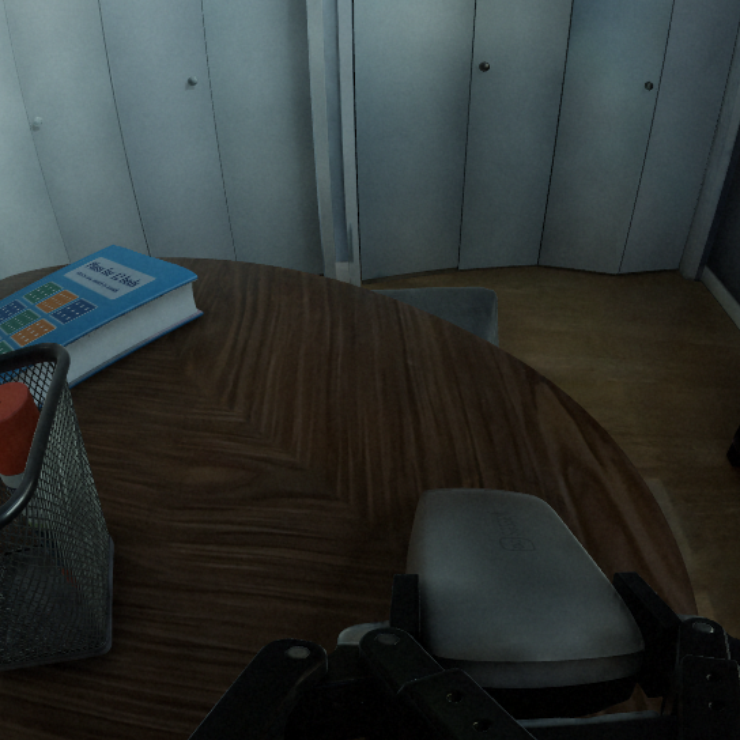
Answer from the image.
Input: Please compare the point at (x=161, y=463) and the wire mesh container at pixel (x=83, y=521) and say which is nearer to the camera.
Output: The wire mesh container at pixel (x=83, y=521)
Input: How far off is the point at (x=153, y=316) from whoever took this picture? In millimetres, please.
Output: Around 414 mm
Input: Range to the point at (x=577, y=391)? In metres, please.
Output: Around 1.847 m
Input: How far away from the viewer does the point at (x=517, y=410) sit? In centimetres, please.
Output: Around 34.3 cm
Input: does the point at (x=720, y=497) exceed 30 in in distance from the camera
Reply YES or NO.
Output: YES
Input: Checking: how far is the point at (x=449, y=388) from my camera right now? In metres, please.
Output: Around 0.361 m
